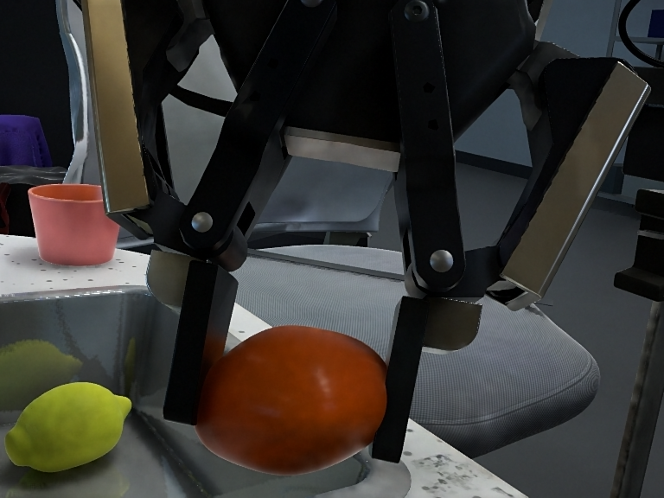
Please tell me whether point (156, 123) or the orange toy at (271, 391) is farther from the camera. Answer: Point (156, 123)
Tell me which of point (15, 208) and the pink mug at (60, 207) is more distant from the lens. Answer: Point (15, 208)
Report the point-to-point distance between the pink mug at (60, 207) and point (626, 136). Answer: About 363mm
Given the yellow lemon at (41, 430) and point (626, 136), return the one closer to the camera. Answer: Point (626, 136)
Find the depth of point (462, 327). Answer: About 180mm
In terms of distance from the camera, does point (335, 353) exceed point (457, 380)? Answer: No
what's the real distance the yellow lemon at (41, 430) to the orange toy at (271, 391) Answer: About 237mm
